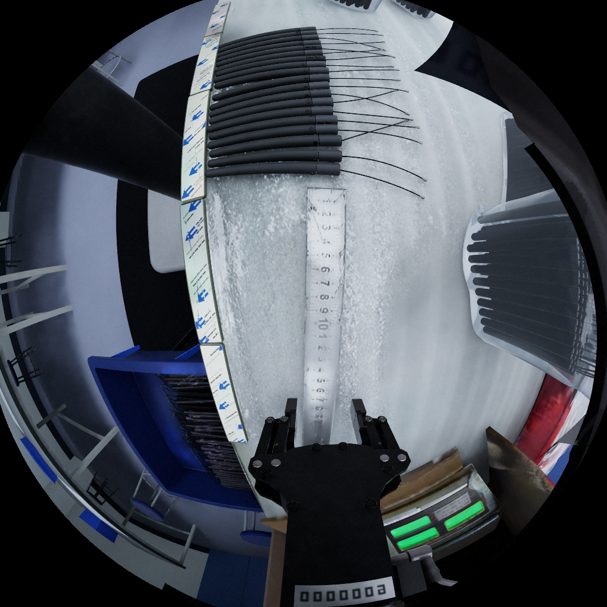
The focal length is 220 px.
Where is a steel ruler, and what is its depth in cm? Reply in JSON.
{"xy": [322, 305], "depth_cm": 16.2}
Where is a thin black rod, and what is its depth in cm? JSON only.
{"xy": [226, 66], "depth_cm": 10.9}
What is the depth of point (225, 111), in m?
0.12
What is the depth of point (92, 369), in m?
0.26
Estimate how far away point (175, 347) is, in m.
0.52
